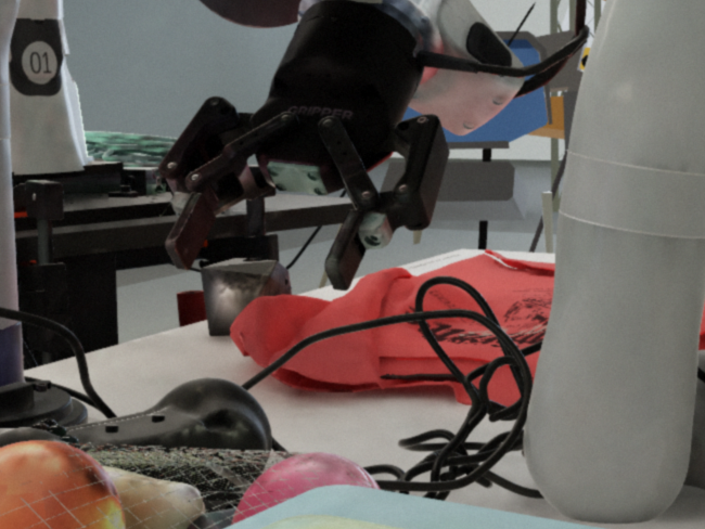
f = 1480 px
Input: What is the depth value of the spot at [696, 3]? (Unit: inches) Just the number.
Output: 24.8
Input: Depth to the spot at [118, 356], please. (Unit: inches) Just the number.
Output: 40.6
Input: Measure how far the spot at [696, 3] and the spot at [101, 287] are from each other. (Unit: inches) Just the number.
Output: 31.5
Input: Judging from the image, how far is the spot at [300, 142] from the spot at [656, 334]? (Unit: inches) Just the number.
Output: 9.4
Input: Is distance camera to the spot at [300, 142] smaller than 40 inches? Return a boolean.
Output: True
